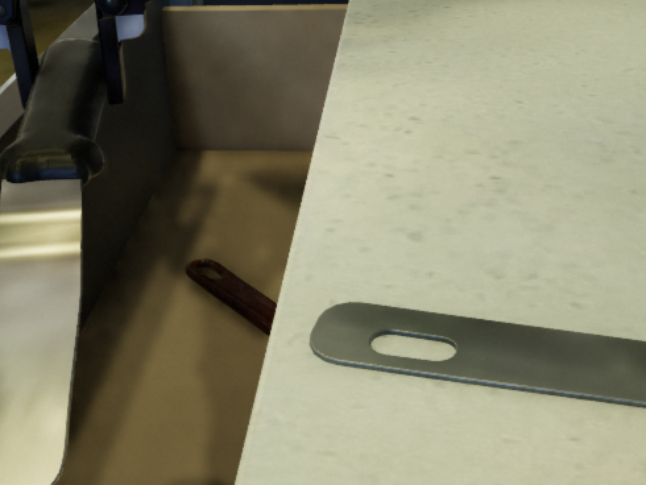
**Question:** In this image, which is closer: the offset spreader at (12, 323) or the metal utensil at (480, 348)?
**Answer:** metal utensil

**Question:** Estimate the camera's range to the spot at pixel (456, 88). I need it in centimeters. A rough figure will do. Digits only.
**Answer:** 35

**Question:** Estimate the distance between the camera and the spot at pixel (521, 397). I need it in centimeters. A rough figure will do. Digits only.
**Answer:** 20

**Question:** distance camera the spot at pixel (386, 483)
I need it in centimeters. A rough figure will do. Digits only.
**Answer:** 18

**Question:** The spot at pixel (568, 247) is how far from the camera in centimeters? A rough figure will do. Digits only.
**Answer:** 25

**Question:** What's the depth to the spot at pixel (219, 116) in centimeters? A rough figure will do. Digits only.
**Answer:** 77

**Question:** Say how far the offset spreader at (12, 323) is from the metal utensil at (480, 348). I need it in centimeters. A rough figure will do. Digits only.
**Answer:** 14

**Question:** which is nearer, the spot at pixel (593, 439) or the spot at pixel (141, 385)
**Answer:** spot at pixel (593, 439)

